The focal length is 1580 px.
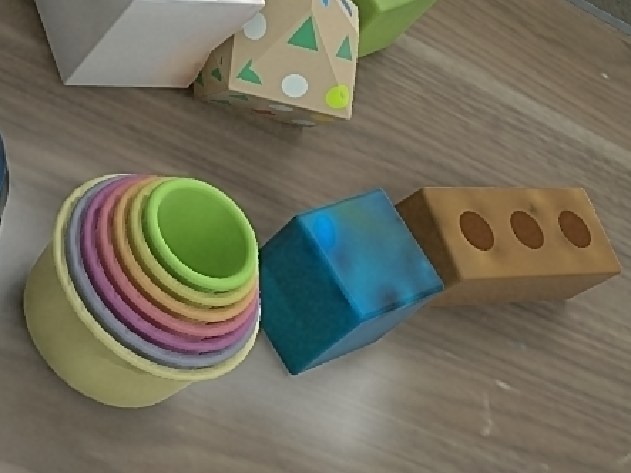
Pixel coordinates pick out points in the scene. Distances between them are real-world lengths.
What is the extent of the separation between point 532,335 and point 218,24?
0.210m

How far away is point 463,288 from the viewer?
0.679 meters

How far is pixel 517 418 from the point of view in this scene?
2.280 feet

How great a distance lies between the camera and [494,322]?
71.8 centimetres

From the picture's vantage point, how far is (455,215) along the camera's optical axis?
2.231 ft

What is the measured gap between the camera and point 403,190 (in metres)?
0.727

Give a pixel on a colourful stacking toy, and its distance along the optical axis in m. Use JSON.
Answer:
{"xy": [84, 358], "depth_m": 0.551}

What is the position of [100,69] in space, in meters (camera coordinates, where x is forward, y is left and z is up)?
(0.635, 0.087, 0.068)

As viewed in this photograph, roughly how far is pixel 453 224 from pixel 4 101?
0.196 m

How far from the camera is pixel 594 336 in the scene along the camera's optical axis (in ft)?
2.469

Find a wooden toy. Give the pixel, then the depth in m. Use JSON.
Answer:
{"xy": [302, 14], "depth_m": 0.650}

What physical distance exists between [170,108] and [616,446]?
0.251 meters

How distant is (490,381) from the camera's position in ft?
2.286

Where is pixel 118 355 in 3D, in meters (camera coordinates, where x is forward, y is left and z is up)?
(0.535, 0.067, -0.040)

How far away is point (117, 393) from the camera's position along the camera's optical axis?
563 mm

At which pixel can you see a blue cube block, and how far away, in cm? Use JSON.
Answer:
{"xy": [335, 268], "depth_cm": 59.9}
